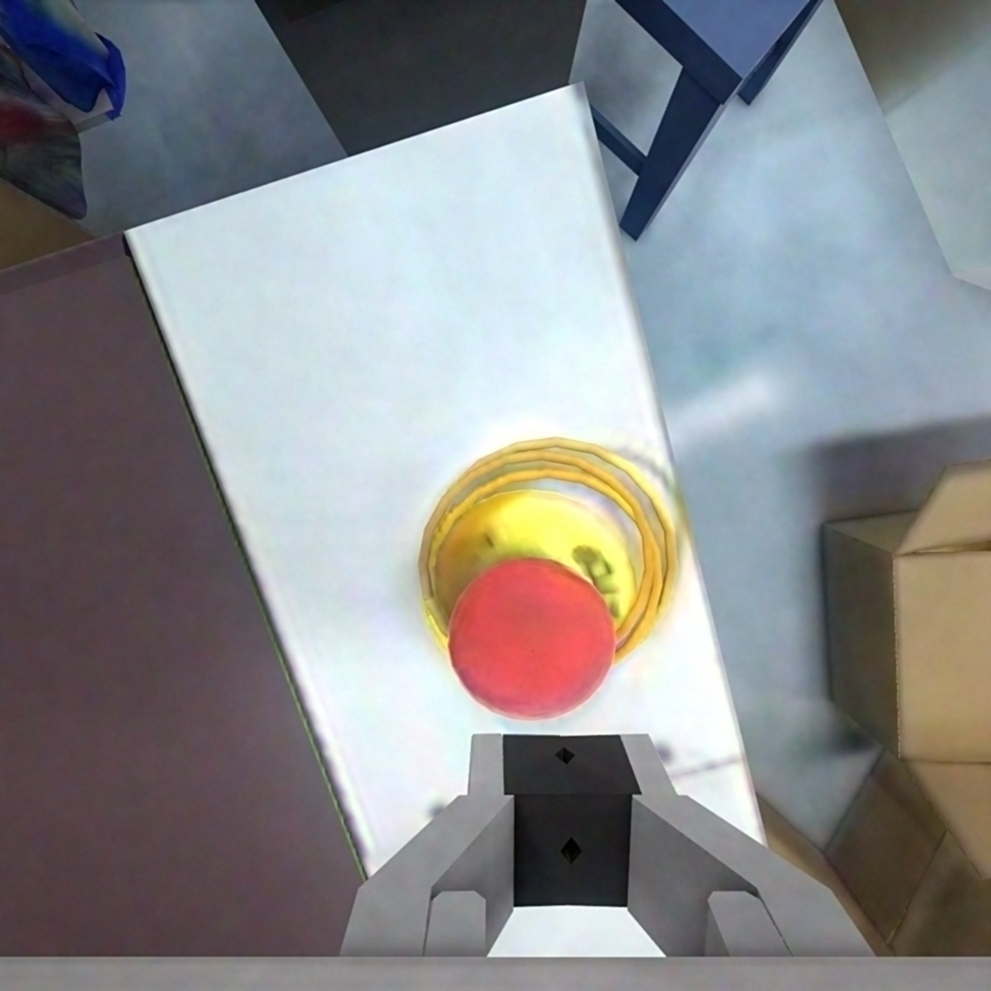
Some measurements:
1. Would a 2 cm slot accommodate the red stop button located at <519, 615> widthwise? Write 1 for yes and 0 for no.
0
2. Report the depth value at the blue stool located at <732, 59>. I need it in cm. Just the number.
55.2
